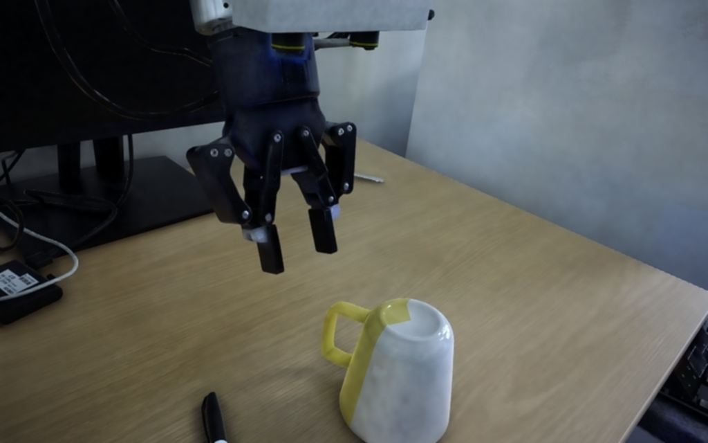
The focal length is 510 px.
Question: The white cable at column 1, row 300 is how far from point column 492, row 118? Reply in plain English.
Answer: It's about 0.931m.

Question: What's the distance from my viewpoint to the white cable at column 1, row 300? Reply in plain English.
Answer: Somewhere near 0.508m.

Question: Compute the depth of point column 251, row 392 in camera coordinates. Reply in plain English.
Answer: Roughly 0.464m from the viewpoint.

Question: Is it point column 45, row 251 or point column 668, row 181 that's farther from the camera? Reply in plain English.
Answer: It's point column 668, row 181.

